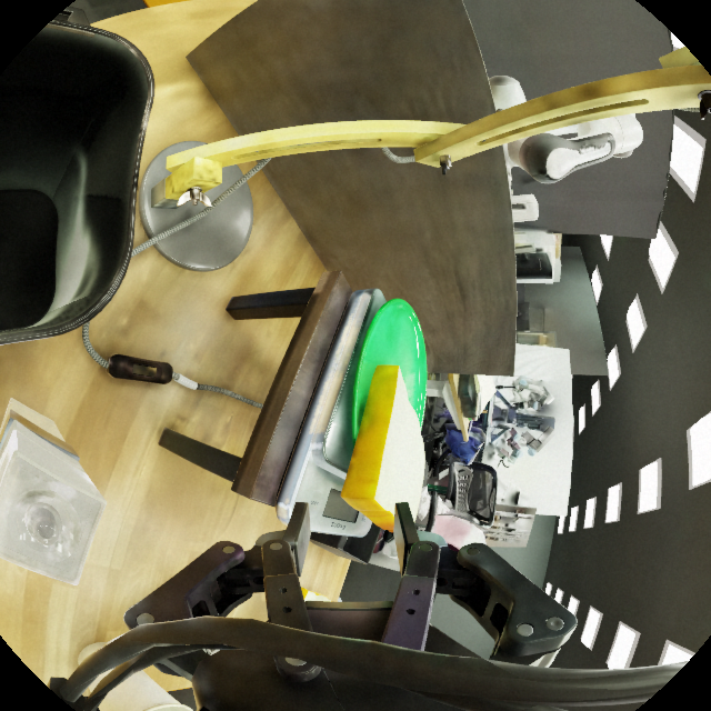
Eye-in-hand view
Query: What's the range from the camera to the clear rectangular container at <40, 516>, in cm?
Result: 6.0 centimeters.
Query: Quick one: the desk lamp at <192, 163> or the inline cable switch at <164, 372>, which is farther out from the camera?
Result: The inline cable switch.
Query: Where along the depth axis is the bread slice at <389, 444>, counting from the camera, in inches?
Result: 7.9 inches.
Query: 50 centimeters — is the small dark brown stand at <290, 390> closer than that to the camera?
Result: Yes.
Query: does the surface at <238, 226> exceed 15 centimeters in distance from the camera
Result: Yes.
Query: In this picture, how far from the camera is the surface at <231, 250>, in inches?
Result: 12.3 inches.
